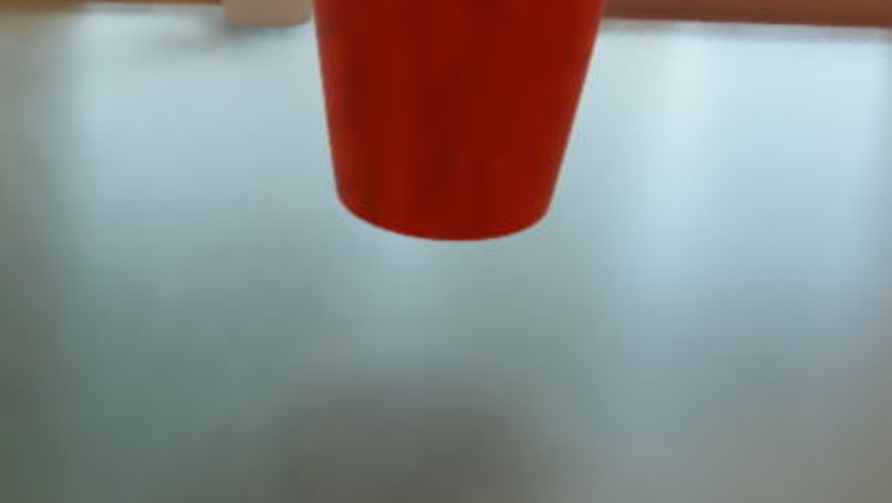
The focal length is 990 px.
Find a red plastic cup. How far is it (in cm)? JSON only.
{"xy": [452, 99], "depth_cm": 20.8}
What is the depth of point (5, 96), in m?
0.467
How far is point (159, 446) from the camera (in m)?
0.214
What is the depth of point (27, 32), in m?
0.603
